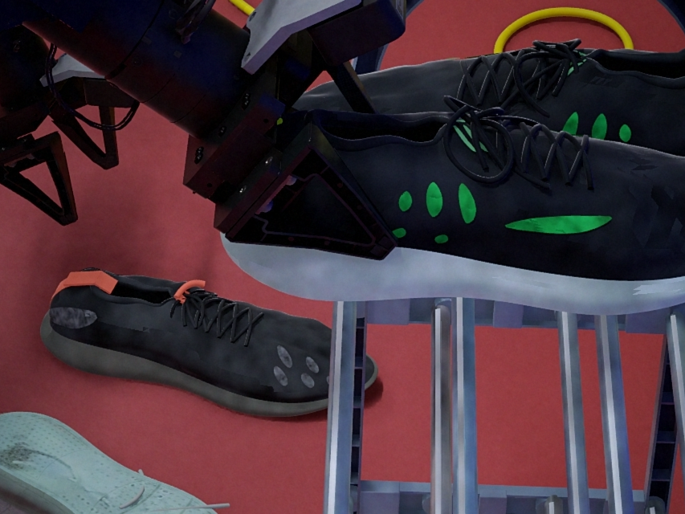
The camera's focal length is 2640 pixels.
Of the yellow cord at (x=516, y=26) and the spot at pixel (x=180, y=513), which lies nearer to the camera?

the spot at pixel (x=180, y=513)

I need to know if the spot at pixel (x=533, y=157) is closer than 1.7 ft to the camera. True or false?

false

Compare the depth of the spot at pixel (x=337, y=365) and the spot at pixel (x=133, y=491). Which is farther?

the spot at pixel (x=133, y=491)

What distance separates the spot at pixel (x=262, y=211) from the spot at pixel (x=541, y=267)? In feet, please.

0.5 ft

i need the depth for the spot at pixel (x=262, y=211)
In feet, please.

4.1 ft

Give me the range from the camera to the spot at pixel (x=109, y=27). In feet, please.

4.1 ft

